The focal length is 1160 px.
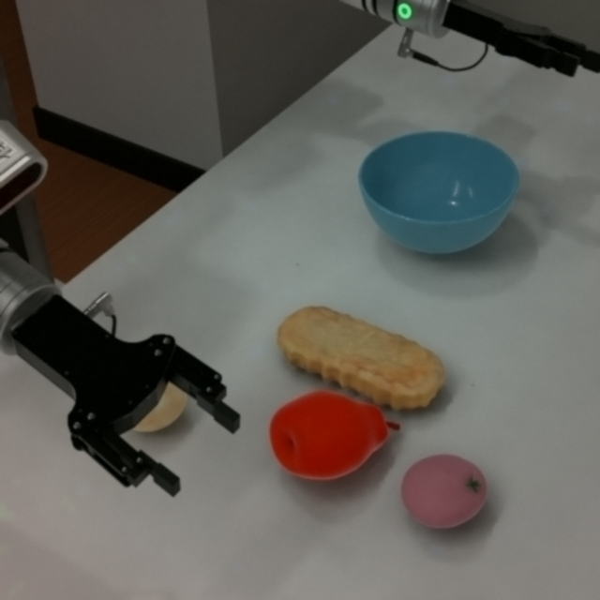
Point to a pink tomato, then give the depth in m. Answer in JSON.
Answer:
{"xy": [433, 495], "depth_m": 0.837}

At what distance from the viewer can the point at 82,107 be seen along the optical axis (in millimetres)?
2515

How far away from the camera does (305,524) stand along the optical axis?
2.873ft

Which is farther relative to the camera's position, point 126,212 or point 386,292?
point 126,212

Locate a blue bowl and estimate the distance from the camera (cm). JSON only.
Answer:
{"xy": [417, 182], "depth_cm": 115.9}

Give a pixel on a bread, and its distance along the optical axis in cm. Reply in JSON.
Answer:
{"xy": [370, 351], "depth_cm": 96.6}

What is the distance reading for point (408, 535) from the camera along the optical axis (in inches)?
34.00

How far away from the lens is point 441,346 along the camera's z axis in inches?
39.97

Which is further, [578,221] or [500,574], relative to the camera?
[578,221]

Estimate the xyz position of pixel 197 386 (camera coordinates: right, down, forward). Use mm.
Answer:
(-64, 54, 724)

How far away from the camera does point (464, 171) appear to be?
1151 mm

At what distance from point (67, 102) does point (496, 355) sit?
5.734 ft

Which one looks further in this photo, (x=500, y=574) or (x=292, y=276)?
(x=292, y=276)

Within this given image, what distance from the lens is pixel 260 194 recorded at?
1.197 meters

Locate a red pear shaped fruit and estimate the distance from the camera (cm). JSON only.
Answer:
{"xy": [335, 436], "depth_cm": 86.3}

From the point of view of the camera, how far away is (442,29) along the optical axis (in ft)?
3.737

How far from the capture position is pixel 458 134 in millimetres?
1139

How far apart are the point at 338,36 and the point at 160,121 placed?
0.459 m

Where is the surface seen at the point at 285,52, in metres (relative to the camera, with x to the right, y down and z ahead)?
(-0.030, -0.513, 2.391)

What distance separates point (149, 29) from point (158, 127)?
0.755 ft

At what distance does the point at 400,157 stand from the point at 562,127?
0.746ft
